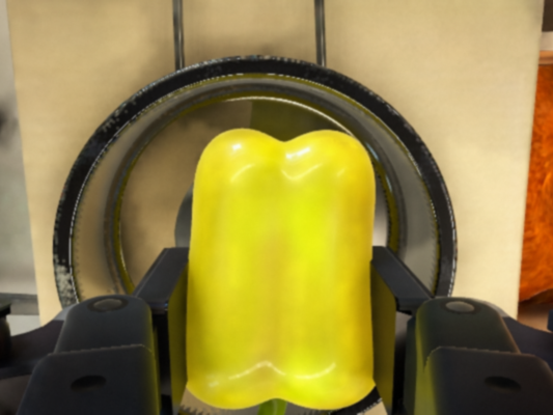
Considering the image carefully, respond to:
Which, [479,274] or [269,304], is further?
[479,274]

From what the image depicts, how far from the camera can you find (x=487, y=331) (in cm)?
7.0

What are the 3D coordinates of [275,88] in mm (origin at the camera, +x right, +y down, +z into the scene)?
(0, -33, 151)

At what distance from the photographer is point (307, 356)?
99 millimetres

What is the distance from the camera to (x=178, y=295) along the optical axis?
97mm

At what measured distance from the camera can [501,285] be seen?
16.9cm

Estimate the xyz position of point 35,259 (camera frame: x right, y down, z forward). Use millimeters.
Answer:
(-72, 16, 160)

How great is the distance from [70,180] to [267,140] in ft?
0.169

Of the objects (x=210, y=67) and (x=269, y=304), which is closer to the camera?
(x=269, y=304)

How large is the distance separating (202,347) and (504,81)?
116 millimetres

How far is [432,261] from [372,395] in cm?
3.8

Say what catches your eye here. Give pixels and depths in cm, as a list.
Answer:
- yellow bell pepper [286,202]: 10.1 cm

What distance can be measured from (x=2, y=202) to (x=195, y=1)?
37.58 inches

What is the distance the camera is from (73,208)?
12.7cm

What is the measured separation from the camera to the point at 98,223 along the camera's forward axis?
0.147 meters

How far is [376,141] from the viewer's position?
15.3 centimetres

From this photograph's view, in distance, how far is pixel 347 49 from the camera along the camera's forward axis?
0.498 feet

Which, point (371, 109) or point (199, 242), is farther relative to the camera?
point (371, 109)
